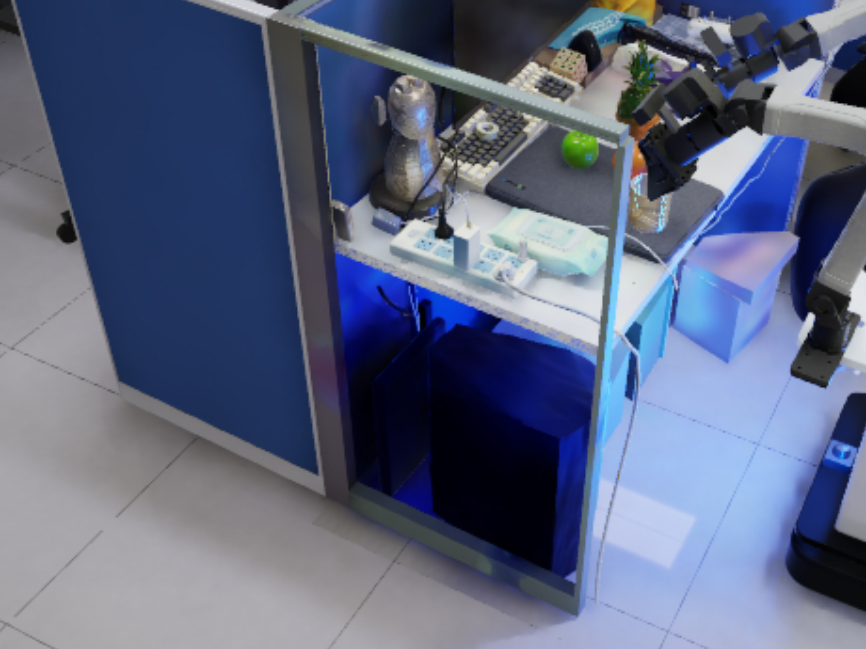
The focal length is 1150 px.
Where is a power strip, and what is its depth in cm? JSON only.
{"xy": [418, 234], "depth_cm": 212.0}
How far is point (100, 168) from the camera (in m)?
2.291
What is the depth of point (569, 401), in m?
2.250
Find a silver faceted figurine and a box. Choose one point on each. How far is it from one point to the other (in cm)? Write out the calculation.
Silver faceted figurine: pixel (398, 185), depth ≈ 217.3 cm
Box: pixel (720, 286), depth ≈ 293.3 cm
Offset across the image ≈ 71.1 cm
Depth offset = 293.3 − 217.3 = 76.0 cm
Straight-line distance = √(offset across the image² + depth offset²) = √(71.1² + 76.0²) = 104.1 cm
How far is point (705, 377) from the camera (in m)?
2.994
